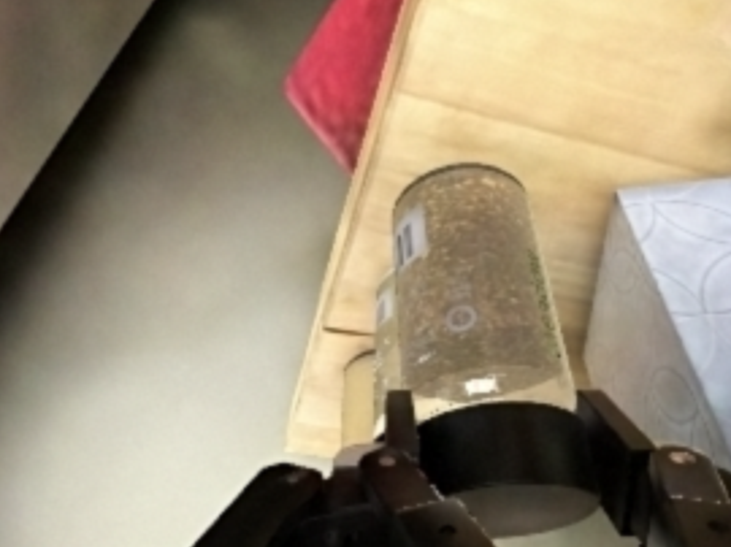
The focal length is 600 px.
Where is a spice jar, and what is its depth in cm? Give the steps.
Pixel: (480, 242)
Endpoints: (395, 297), (549, 284)
Span in pixels = √((549 − 395)² + (297 − 284)²) = 155 px
True span ≈ 4.5 cm
Depth = focal length × true span ÷ span in pixels = 600 × 4.5 ÷ 155 = 17.4 cm
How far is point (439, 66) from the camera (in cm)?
22.0
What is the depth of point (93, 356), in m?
0.442
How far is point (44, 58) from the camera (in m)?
0.416
